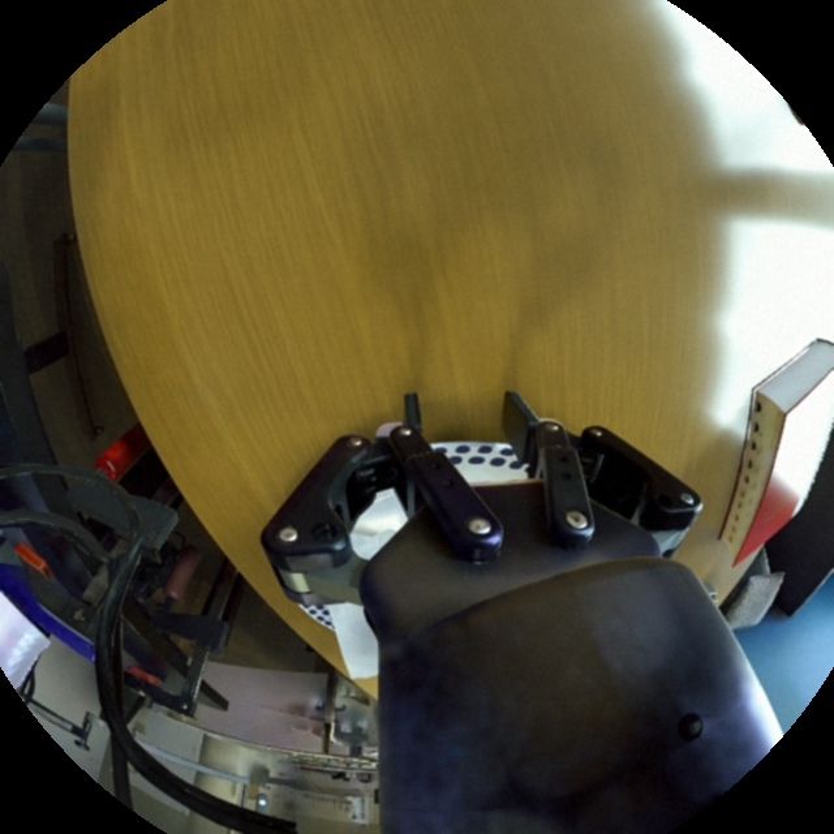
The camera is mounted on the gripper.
**How far would the fingers have to move in a straight line to touch the spot at (x=735, y=306)?
Options: 0.104 m | 0.048 m | 0.225 m**
0.225 m

**What planar nudge makes the fingers point straight at the spot at (x=231, y=220)?
Options: 0.115 m left, 0.103 m up | 0.115 m right, 0.103 m up | 0.115 m left, 0.103 m down | 0.115 m right, 0.103 m down**
0.115 m left, 0.103 m up

**What move do the gripper fingers need, in their own frame, to reach the spot at (x=253, y=94)?
Options: 0.104 m left, 0.174 m up, 0.011 m forward | 0.104 m left, 0.174 m down, 0.011 m forward | 0.104 m right, 0.174 m down, 0.011 m forward | 0.104 m right, 0.174 m up, 0.011 m forward**
0.104 m left, 0.174 m up, 0.011 m forward

